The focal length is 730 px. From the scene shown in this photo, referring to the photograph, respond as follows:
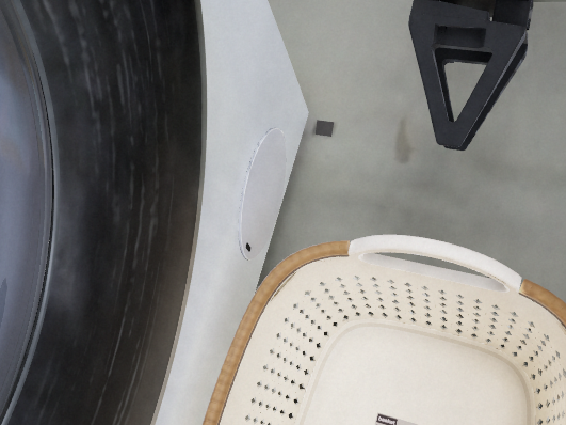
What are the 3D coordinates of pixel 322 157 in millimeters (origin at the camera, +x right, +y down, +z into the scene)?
(38, -52, 699)

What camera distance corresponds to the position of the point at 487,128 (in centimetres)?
67.0

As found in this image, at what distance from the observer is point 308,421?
613 mm

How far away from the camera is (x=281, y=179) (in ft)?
2.100

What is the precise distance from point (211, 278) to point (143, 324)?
0.149m

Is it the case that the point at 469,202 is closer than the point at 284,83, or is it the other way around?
the point at 284,83

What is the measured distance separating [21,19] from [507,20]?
10.91 inches

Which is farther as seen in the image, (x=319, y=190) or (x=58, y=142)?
(x=319, y=190)

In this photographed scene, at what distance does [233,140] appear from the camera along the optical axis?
0.514 metres

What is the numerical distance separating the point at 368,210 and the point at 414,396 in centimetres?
17.0

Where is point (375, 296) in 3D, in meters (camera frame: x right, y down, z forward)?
(0.073, 0.066, 0.579)

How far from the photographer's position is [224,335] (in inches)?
22.74

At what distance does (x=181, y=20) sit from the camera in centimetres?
34.9

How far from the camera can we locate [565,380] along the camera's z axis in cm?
48.9

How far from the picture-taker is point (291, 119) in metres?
0.634

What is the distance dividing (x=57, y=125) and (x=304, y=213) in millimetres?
387

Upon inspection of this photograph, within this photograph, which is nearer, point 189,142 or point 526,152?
point 189,142
